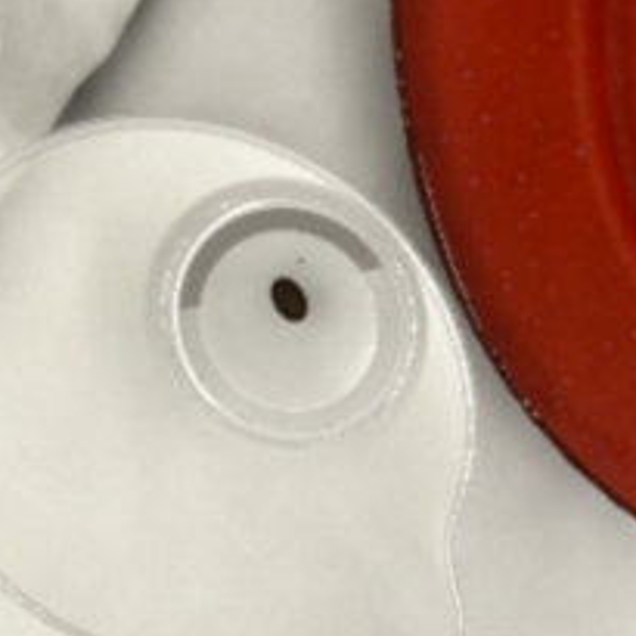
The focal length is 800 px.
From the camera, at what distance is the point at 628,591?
0.653 ft

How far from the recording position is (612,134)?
0.17m

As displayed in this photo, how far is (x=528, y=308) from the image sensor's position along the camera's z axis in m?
0.16

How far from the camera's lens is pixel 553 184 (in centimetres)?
16.2
